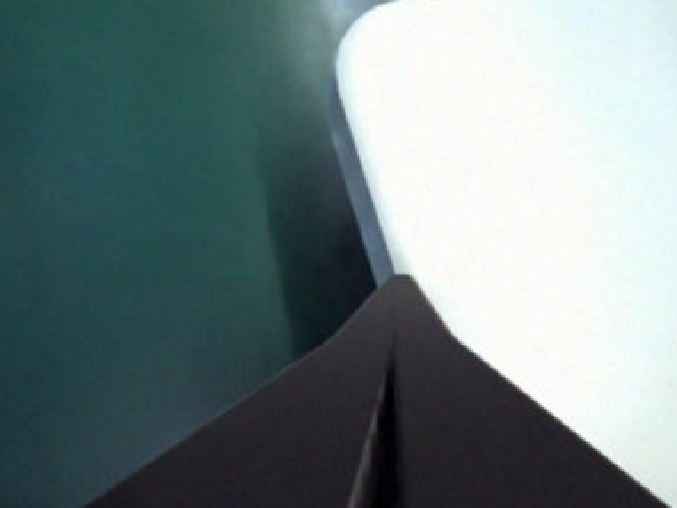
Need depth of the spot at 155,263 from the camera. Tell me briefly.

Roughly 15.2 centimeters from the viewpoint.

Relative to the gripper, how far over to the left or right is the spot at 155,263? Tell me briefly.

It comes to 6.4 centimeters left.

